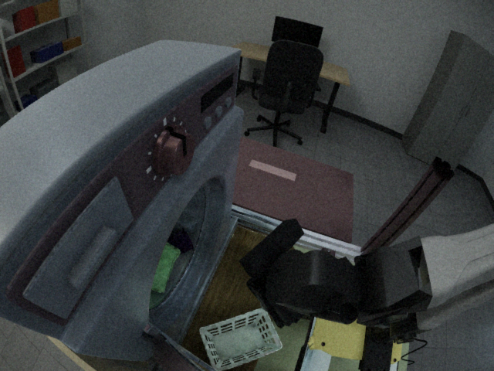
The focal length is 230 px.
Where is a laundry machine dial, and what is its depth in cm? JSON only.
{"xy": [177, 143], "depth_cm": 18.3}
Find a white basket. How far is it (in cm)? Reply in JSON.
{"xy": [244, 340], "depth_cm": 44.2}
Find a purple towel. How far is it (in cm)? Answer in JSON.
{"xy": [184, 239], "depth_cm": 43.4}
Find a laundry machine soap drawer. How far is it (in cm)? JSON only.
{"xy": [69, 263], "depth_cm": 10.9}
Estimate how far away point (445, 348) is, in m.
1.026
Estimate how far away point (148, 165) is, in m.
0.181
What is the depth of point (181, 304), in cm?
39.8
